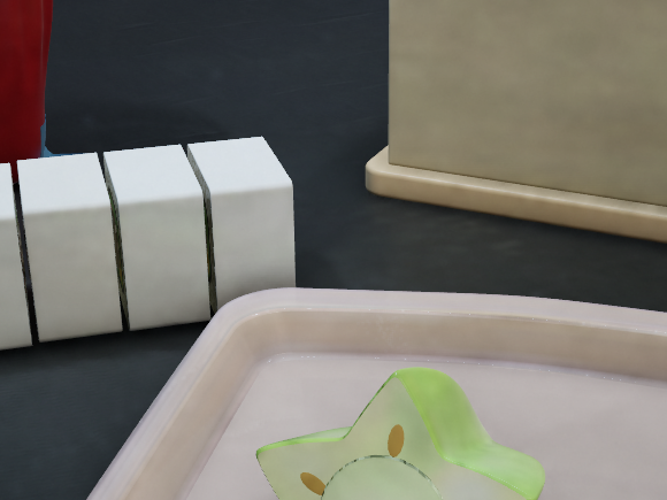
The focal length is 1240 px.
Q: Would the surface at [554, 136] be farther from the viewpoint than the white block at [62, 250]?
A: yes
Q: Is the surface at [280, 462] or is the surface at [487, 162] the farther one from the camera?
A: surface at [487, 162]
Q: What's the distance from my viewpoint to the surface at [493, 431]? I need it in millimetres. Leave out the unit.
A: 272
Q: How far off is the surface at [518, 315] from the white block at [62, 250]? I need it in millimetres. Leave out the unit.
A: 113
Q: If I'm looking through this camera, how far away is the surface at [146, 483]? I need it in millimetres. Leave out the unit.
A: 243
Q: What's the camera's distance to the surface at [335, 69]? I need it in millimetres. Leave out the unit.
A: 533
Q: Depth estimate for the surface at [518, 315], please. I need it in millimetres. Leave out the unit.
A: 300
